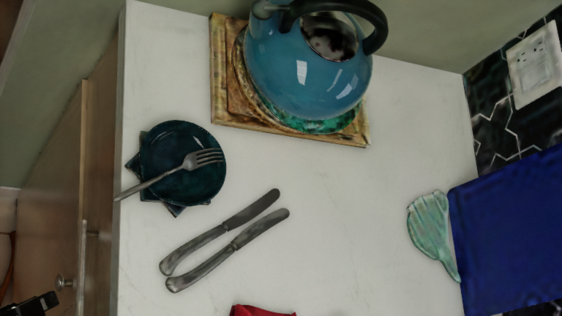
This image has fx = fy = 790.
Operator: Let me know whether the spot at pixel (121, 224) is farther from the camera than 400 millimeters. Return a boolean.
Robot: True
Operator: Please report the distance between the lens and the blue kettle at (293, 64). Report lengths in millimeters.
Robot: 1112 millimeters
Operator: Which is closer to where the photo was taken from, the table knife at (273, 195) or the spot at pixel (497, 133)?
Robot: The table knife at (273, 195)
Operator: How far is the blue kettle at (293, 64) to the round kettle stand at (255, 107)? Report lengths in millimeters.
Robot: 110 millimeters
Operator: Let me know the depth of the round kettle stand at (255, 107). Report lengths in millimeters.
Robot: 1189 millimeters
Operator: What is the distance between the table knife at (273, 195) and the spot at pixel (552, 68), measured point to point? Report lengths in millimeters.
Robot: 504 millimeters
